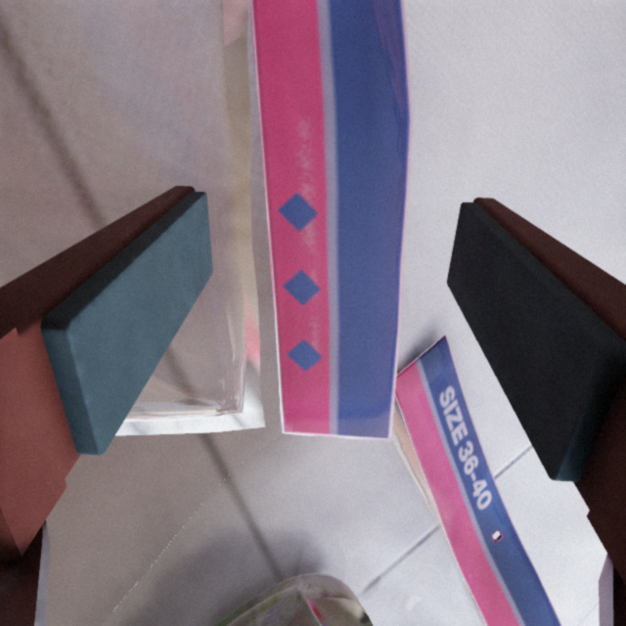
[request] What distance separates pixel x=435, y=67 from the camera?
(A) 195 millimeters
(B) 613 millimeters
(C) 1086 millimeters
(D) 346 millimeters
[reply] A
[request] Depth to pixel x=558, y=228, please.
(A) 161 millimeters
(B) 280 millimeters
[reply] B
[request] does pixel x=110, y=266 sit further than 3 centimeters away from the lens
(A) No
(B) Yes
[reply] B
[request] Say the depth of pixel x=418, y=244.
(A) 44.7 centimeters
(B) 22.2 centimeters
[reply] B
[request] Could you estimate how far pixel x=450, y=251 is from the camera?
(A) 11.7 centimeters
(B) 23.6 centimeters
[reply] B
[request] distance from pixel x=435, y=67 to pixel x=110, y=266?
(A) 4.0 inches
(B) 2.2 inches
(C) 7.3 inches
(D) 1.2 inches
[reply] C
